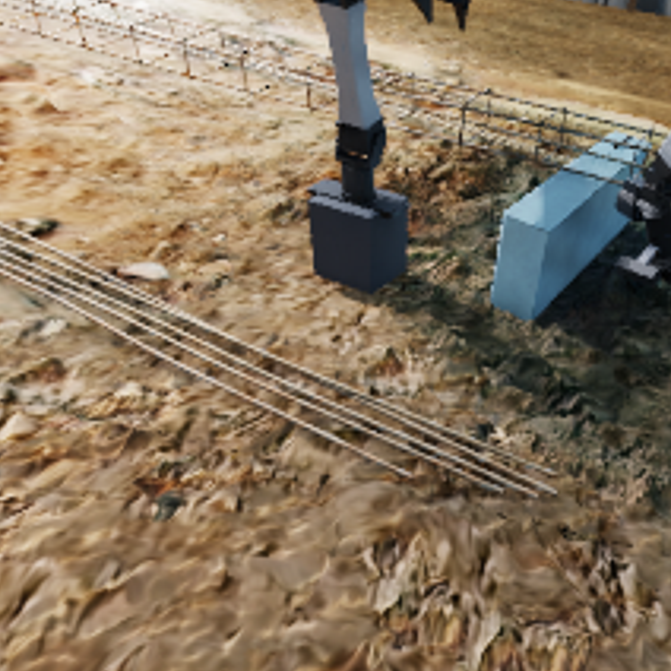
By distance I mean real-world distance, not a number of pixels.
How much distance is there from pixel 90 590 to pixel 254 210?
112.4cm

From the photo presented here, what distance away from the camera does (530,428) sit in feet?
3.43

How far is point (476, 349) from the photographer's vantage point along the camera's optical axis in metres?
1.21

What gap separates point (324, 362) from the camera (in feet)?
4.03

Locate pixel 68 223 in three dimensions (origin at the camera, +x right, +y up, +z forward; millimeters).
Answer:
(-533, 209, 1765)

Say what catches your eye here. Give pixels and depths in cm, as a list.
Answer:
- light blue rectangular block (536, 245): 125.8 cm

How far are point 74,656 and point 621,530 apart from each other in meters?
0.68

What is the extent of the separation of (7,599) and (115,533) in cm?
13.0

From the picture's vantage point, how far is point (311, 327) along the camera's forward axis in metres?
1.33

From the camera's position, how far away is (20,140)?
2.15m

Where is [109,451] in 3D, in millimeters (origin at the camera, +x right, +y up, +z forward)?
(-300, -181, 1077)

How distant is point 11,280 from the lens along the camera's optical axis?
4.954 feet

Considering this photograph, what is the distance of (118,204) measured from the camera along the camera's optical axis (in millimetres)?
1855

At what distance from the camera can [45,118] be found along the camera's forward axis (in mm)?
2351

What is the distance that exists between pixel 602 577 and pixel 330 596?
1.161 feet
